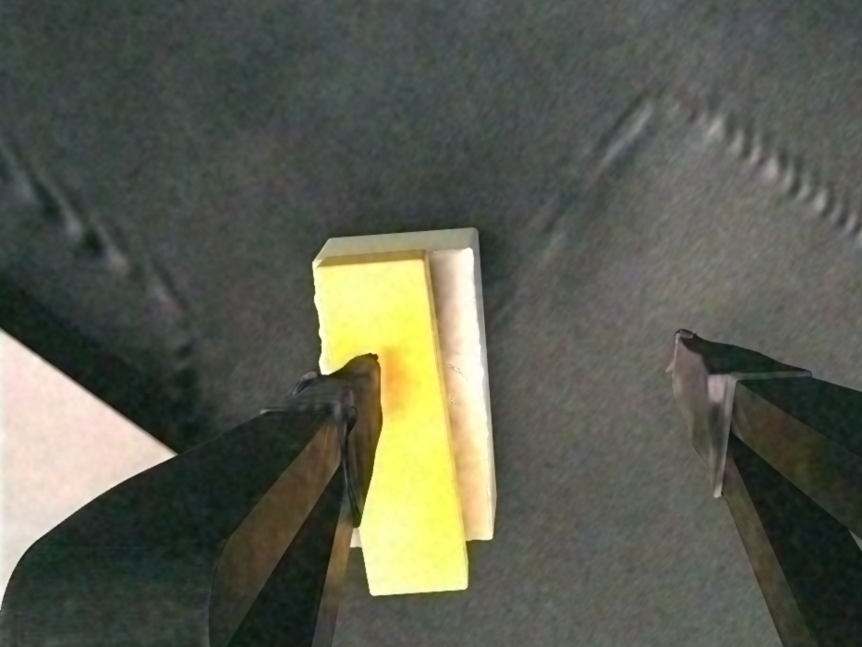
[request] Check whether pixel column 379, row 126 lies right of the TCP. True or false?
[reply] False
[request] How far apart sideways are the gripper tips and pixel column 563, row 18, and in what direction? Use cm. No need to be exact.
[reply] Right 1 cm
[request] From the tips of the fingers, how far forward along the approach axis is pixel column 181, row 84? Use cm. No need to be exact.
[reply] 6 cm
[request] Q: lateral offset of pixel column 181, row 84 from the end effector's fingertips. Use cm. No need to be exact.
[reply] Left 8 cm
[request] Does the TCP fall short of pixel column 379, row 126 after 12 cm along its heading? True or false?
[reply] False
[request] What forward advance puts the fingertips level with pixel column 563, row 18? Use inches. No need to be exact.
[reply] 2 in
